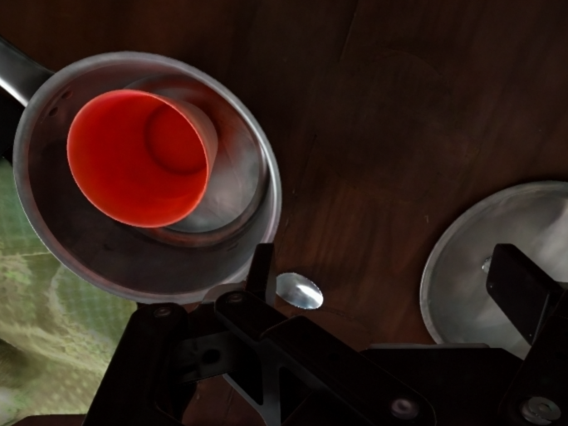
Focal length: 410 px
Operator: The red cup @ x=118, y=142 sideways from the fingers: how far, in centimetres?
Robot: 15.4 centimetres left
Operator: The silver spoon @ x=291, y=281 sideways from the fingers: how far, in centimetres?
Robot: 4.6 centimetres left
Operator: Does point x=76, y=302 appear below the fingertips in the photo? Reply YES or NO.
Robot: YES
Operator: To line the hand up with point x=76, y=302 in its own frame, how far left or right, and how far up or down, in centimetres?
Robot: 22.5 centimetres left / 11.4 centimetres down
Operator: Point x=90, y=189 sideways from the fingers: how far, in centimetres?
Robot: 15.5 centimetres left
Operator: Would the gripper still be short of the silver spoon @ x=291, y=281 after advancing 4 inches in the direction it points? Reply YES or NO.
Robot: YES
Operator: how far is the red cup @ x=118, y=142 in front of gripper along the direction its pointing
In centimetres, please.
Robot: About 11.9 centimetres
